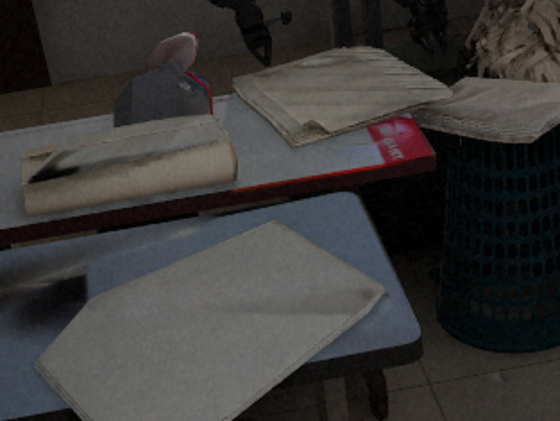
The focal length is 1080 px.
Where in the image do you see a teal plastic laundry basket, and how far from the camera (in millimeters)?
(512,249), 3275 millimeters

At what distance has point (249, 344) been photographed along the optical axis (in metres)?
1.84

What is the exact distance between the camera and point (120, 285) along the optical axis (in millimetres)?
2058

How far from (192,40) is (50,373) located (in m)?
1.01

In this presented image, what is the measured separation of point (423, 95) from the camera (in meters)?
2.62

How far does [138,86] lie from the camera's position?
258.3 cm

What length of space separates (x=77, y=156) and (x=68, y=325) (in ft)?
1.64

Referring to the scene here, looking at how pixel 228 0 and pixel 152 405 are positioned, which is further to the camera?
pixel 228 0

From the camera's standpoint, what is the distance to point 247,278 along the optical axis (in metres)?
2.02

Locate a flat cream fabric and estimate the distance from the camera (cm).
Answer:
(199, 375), 177.9 cm

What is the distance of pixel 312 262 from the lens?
204.6cm

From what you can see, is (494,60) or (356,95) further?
(494,60)

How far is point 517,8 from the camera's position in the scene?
10.227ft

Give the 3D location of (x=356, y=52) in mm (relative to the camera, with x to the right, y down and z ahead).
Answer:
(209, -428, 2925)

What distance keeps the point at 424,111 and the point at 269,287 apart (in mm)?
1031

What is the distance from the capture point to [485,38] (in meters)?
3.14

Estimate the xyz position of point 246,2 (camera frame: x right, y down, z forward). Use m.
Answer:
(-0.085, -0.521, 2.702)

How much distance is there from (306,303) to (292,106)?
845mm
